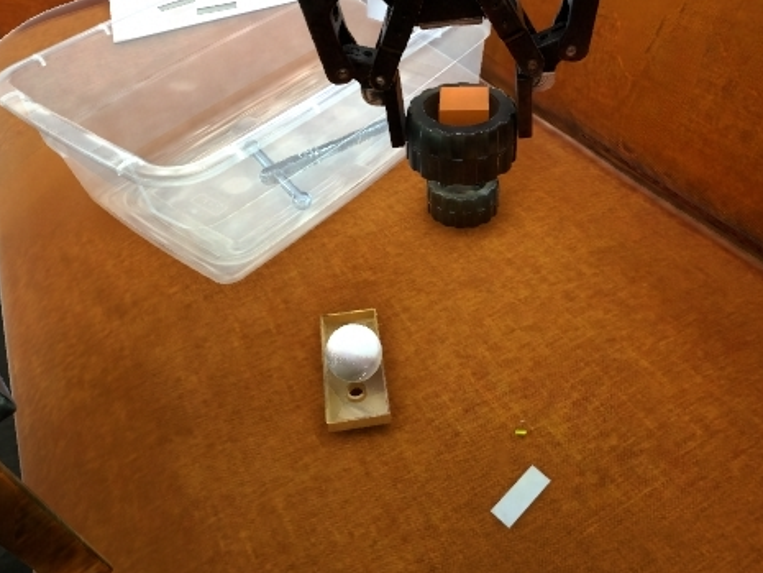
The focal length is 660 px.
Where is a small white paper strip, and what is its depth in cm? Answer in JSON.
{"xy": [516, 496], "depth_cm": 36.3}
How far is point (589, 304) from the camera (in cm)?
46.5
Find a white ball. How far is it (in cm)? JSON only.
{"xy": [347, 363], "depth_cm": 40.7}
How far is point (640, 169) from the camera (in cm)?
57.8
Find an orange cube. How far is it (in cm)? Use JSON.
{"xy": [456, 109], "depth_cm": 33.6}
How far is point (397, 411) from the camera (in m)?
0.41
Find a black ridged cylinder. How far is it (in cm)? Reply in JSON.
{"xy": [479, 150], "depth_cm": 33.5}
